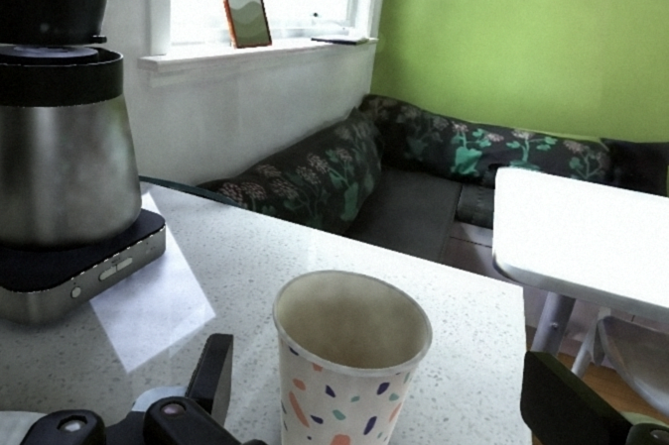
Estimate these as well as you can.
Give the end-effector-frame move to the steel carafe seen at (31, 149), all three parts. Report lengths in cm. left 23.7 cm, up 5.7 cm, forward 23.6 cm
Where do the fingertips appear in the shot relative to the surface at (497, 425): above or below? above
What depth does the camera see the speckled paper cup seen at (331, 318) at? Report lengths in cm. approx. 30.6 cm
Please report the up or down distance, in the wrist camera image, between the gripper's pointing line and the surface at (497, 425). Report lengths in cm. down 13.7 cm
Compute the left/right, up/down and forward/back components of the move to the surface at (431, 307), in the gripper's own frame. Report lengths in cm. right 11.9 cm, down 10.3 cm, forward 29.5 cm
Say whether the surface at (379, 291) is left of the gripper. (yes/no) no
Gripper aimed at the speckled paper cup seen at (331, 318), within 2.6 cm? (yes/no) no
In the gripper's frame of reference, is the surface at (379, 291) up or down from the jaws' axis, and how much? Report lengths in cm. down 2.9 cm
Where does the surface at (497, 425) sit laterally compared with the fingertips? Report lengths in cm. right 12.6 cm
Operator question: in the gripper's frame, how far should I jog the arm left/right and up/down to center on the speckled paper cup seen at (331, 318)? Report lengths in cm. right 0.4 cm, down 5.1 cm
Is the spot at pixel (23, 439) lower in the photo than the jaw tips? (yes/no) yes
